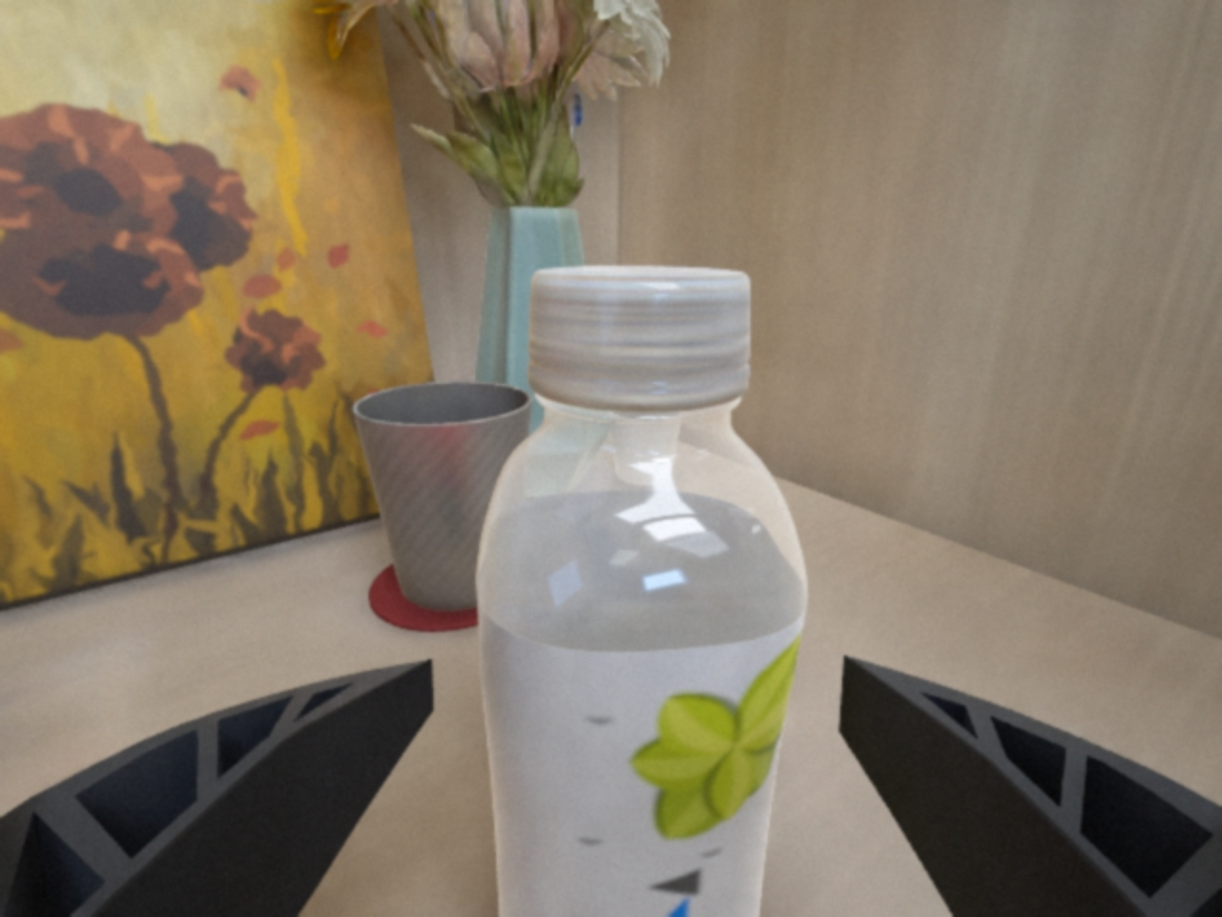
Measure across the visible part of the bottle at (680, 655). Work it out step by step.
Physical size ≈ 5.6 cm
Edge pixels: (479, 655), (797, 655)
Apparent size = 797 - 479 = 318 px
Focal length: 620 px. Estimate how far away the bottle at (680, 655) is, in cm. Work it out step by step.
Distance from the camera = focal length × physical size / apparent size = 620 × 5.6 / 318 = 10.9 cm
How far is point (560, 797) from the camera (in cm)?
11.1
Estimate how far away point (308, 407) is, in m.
0.39
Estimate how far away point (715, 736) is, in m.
0.11
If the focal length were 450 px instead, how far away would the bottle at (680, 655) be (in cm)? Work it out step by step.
Distance from the camera = focal length × physical size / apparent size = 450 × 5.6 / 318 = 7.9 cm
